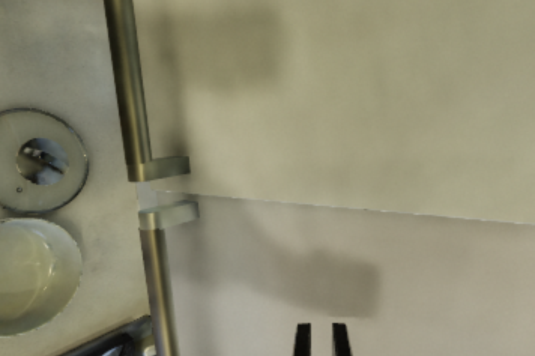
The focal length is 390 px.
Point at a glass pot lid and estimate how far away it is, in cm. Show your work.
Pixel: (51, 171)
Endpoints: (27, 108), (27, 212)
Size in pixels = 212 - 108 = 104 px
Real size: about 16.9 cm
Distance = focal length * real size / size in pixels = 390 * 16.9 / 104 = 63.4 cm
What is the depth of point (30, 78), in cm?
63.2
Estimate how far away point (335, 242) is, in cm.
20.1
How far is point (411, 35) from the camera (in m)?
0.157
